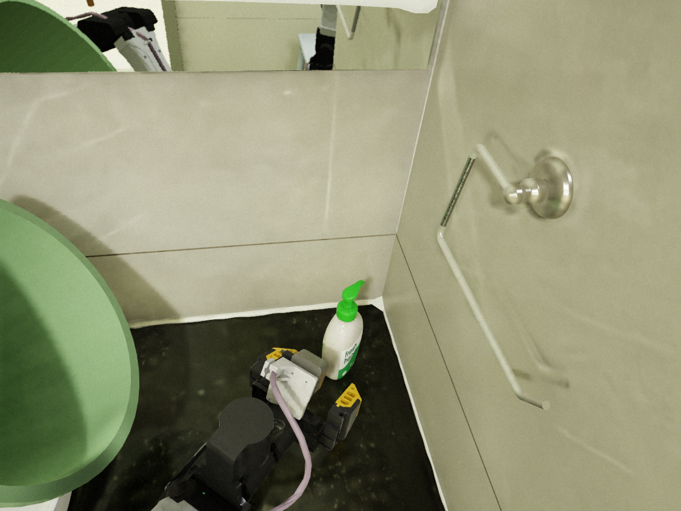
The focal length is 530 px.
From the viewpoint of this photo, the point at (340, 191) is 72.9 centimeters away.
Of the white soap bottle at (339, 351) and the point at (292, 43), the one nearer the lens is the point at (292, 43).
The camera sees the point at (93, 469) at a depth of 49.3 centimeters.
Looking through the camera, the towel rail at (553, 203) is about 39.5 centimeters away.
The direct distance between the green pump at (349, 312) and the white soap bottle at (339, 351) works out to 6.4 centimeters.
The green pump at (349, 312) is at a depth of 71.5 centimeters.
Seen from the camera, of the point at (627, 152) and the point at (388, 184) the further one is the point at (388, 184).
